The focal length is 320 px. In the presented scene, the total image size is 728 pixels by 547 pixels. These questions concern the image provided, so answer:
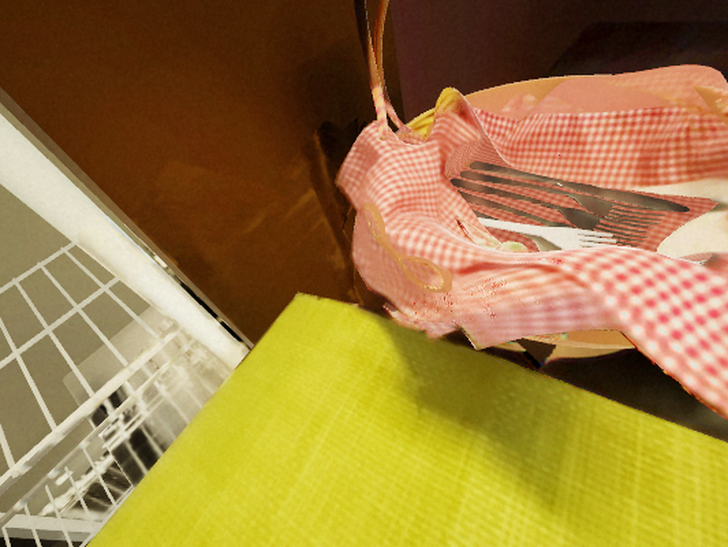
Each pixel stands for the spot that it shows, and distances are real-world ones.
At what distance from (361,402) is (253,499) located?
95 millimetres

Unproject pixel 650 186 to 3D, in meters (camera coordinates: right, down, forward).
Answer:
(0.261, -0.079, 0.276)

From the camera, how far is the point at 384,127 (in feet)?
0.902

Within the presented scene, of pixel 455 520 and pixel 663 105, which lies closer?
pixel 455 520

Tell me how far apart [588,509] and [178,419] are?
45.7 cm

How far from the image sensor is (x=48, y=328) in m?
0.362

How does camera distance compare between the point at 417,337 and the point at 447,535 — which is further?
the point at 417,337

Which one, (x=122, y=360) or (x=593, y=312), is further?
(x=122, y=360)

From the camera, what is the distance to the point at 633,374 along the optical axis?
216 millimetres

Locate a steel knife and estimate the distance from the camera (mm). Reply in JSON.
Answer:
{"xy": [633, 200], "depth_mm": 282}

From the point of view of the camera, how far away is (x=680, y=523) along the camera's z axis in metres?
0.161

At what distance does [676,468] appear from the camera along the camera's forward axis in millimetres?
175

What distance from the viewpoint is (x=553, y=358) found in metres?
0.236

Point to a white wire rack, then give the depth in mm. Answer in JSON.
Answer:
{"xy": [150, 391], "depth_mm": 473}

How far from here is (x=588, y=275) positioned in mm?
130

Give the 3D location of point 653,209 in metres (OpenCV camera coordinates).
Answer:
(0.254, -0.056, 0.266)

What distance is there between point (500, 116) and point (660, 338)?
1.108ft

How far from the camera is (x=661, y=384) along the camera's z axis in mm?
208

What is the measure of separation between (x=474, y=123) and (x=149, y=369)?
55.6 cm

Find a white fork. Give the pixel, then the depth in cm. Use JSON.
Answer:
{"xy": [577, 235], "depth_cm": 25.8}
